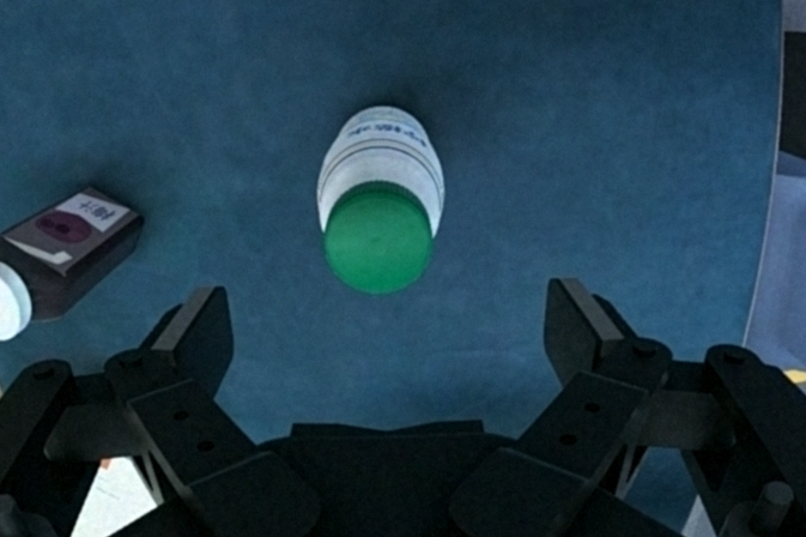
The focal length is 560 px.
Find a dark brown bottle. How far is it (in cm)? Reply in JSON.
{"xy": [58, 243], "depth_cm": 31.5}
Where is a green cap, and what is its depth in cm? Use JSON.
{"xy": [359, 247], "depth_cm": 20.9}
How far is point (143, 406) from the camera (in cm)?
8.0
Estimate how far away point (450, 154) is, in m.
0.391
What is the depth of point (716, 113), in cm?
37.4
